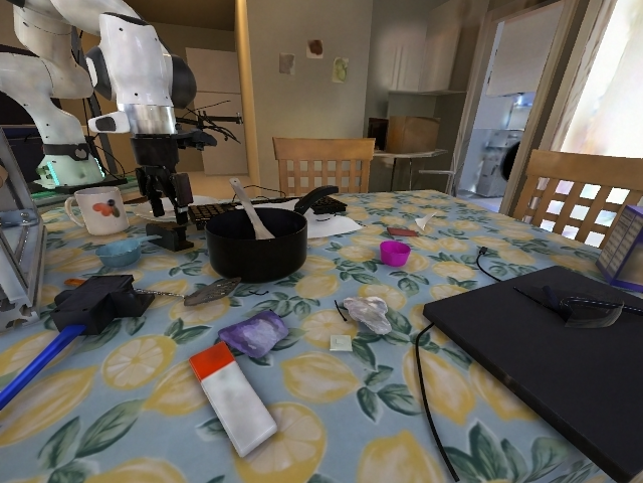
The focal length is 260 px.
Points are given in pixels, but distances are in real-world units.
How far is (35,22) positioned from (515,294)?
1262 millimetres

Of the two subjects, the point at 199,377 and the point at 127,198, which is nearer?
the point at 199,377

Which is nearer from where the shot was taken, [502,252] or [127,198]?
[502,252]

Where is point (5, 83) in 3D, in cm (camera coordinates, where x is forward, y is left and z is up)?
(74.8, 89.7, 44.9)

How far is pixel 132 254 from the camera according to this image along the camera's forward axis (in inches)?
19.21

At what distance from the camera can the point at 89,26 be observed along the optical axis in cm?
55.7

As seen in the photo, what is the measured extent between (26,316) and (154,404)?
25.0cm

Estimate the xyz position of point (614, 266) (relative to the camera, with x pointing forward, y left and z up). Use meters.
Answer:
(0.475, -0.528, -0.044)

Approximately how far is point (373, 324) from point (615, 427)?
22.7 cm

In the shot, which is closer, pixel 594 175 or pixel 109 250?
pixel 109 250

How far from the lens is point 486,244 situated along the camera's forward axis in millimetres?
630

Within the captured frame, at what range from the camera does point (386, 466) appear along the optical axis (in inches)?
8.50

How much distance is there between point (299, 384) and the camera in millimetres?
281

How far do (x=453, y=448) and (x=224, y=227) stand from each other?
1.593ft

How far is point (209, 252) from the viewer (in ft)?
1.480

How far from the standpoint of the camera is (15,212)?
1.854 ft

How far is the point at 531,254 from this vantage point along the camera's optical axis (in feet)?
1.920
